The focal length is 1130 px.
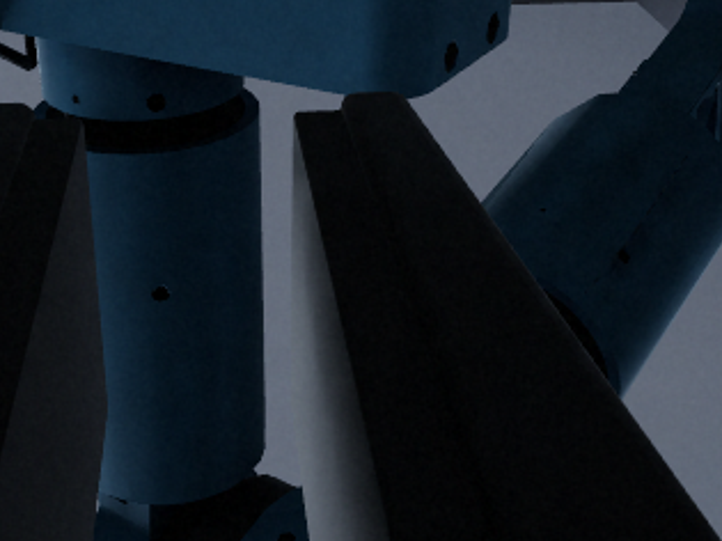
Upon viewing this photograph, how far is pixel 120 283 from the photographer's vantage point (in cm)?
22.7

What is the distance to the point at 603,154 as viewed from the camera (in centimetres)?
35.1

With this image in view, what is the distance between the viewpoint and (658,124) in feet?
1.189

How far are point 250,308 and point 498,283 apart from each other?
0.654ft

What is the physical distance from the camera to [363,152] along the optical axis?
6.4 cm

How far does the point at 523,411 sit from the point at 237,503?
0.235 metres

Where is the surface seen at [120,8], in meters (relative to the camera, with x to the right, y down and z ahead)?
(-0.042, -0.046, 0.196)

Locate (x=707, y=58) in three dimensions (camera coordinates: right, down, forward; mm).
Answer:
(116, -72, 404)

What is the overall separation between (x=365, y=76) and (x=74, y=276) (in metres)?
0.122

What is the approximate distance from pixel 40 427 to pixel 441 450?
1.9cm

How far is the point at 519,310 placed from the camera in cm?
4.8

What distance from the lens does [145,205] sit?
0.219 m

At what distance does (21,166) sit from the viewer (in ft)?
0.202

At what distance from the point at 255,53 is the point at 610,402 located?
0.153 metres

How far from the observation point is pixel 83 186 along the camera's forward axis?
0.224 ft

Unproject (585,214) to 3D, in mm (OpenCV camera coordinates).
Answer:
(63, -16, 332)

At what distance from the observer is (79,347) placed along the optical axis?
0.207 ft
